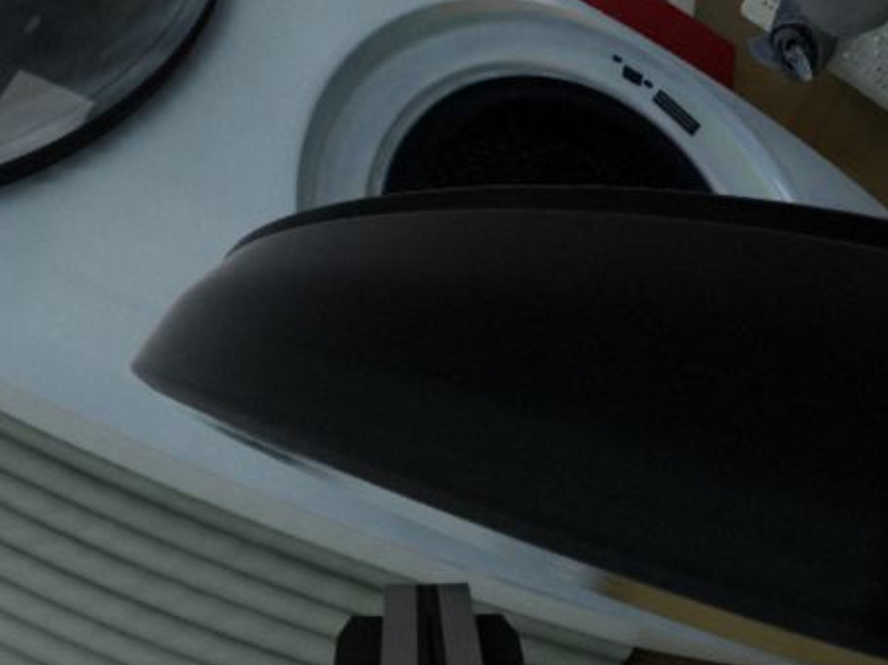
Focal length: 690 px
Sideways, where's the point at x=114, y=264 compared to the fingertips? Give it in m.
0.194 left
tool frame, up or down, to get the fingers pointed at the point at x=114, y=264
down
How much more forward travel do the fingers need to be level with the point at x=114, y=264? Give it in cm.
35.8
